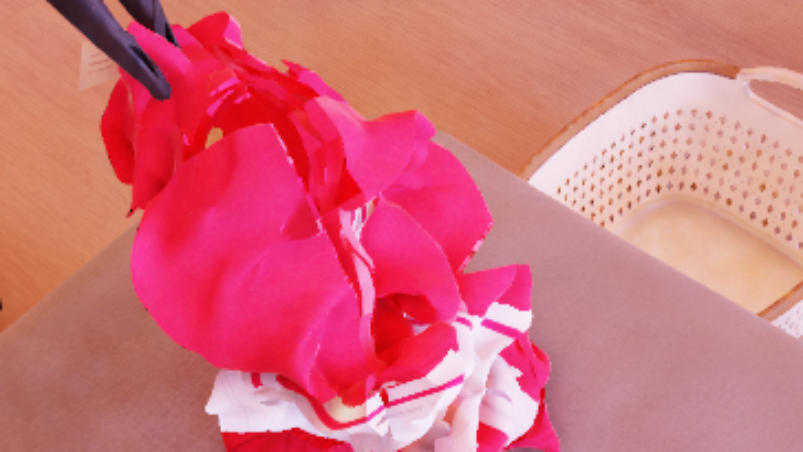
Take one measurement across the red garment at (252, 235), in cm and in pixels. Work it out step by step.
Actual size ~ 21.0 cm
Opposite edges: (110, 162), (493, 360)
Size in pixels = sqrt((493 - 110)**2 + (360 - 162)**2) = 431 px
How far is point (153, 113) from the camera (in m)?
0.674
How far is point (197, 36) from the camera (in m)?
0.707
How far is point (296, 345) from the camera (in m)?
0.639
